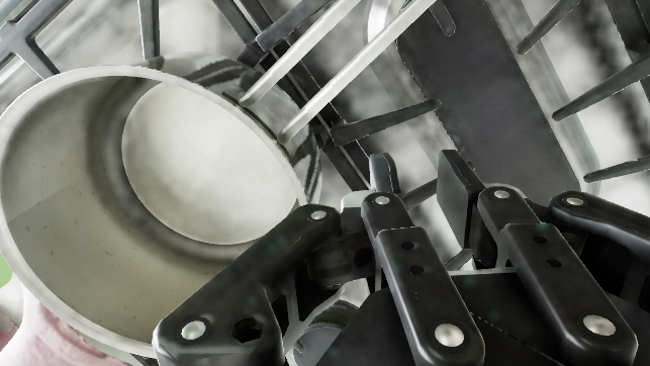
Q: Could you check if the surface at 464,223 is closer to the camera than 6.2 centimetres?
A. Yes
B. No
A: B. No
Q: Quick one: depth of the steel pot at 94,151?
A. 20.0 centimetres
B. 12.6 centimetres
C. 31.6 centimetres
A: C. 31.6 centimetres
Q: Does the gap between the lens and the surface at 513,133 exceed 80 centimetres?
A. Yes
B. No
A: B. No
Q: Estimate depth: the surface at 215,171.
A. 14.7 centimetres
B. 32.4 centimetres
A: B. 32.4 centimetres
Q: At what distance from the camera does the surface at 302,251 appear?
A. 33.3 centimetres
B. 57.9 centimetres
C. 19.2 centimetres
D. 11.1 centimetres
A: D. 11.1 centimetres
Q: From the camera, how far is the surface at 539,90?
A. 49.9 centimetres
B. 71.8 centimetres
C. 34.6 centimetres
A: C. 34.6 centimetres
